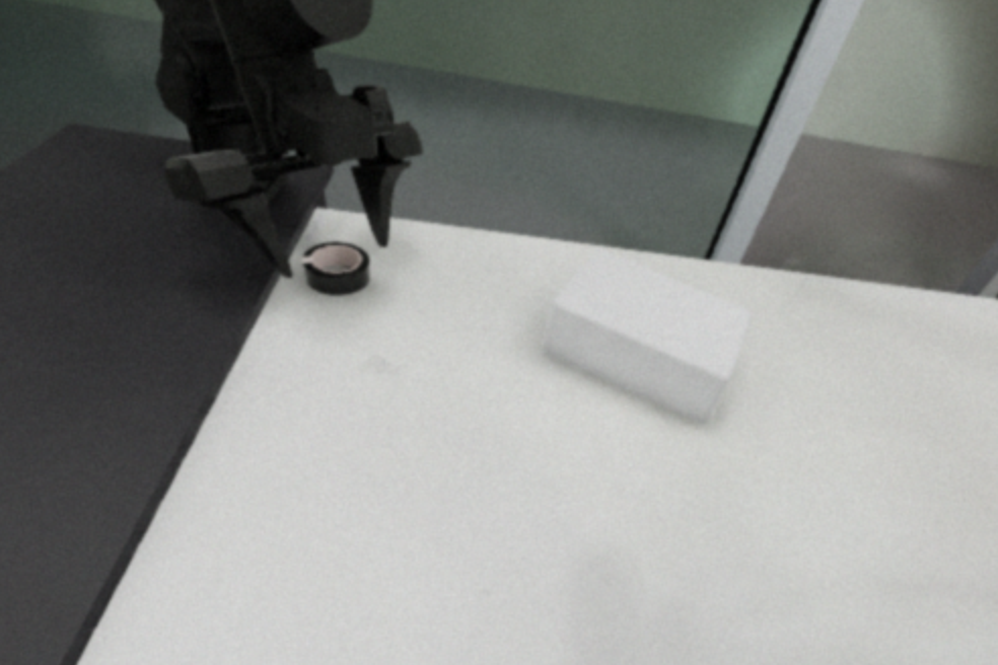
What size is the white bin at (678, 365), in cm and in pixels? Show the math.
Actual span ≈ 15.0 cm
Edge pixels: (559, 293), (733, 370)
Apparent span = √((733 - 559)² + (370 - 293)²) = 190 px
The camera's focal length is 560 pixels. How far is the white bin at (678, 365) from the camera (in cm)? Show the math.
Depth = focal length · actual span / apparent span = 560 · 15.0 / 190 = 44.2 cm
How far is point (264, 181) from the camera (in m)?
0.538
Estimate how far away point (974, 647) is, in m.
0.363
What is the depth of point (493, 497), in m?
0.373
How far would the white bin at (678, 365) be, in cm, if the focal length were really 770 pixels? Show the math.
Depth = focal length · actual span / apparent span = 770 · 15.0 / 190 = 60.8 cm
